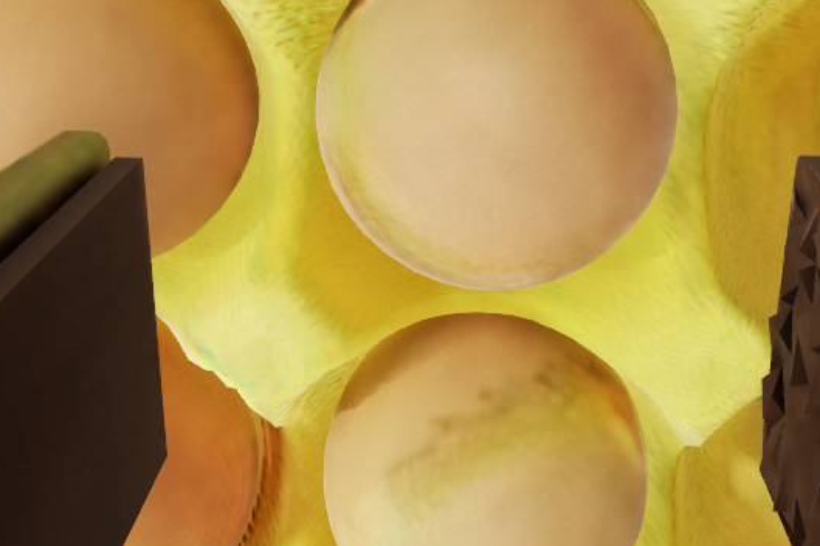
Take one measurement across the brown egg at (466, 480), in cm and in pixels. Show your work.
Real size ≈ 4.1 cm
Opposite edges: (324, 480), (647, 480)
Size in pixels = 647 − 324 = 323 px
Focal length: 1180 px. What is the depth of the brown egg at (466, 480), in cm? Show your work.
Distance from the camera = focal length × real size ÷ size in pixels = 1180 × 4.1 ÷ 323 = 15.0 cm
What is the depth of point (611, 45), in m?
0.12
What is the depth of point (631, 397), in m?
0.16
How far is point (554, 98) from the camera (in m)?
0.12
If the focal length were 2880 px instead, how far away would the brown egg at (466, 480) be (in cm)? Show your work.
Distance from the camera = focal length × real size ÷ size in pixels = 2880 × 4.1 ÷ 323 = 36.6 cm
